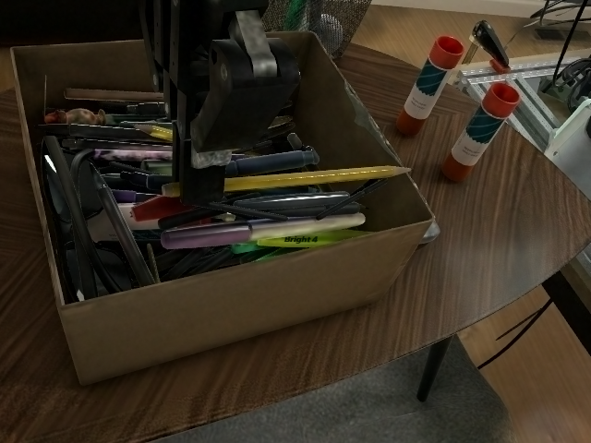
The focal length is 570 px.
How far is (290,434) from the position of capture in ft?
2.807

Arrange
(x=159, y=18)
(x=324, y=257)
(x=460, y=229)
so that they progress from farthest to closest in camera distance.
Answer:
(x=460, y=229)
(x=324, y=257)
(x=159, y=18)

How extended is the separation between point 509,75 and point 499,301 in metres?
0.624

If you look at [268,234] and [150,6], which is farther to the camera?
[268,234]

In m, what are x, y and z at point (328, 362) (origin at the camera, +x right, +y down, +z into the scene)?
(0.024, 0.102, 0.416)

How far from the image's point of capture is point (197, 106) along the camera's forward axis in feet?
0.905

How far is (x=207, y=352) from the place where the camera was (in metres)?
0.400

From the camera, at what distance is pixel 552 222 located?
0.557 metres

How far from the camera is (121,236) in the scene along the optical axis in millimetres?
371

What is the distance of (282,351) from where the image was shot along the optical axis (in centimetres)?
41.3

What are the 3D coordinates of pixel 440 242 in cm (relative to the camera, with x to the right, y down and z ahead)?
(12.9, 1.8, 51.0)

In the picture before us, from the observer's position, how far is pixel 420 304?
465 mm

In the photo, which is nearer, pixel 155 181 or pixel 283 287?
pixel 155 181

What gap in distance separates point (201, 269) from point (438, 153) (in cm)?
30.1

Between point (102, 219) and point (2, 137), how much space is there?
0.155 m

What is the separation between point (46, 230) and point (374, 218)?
23.4 centimetres

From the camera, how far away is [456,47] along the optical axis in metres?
0.522

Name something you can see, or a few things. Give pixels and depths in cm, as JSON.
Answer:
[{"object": "blue-grey pen", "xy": [290, 158], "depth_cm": 33.3}, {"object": "long yellow pencil", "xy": [329, 175], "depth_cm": 33.0}, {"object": "pen holder", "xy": [335, 55], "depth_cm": 63.6}]
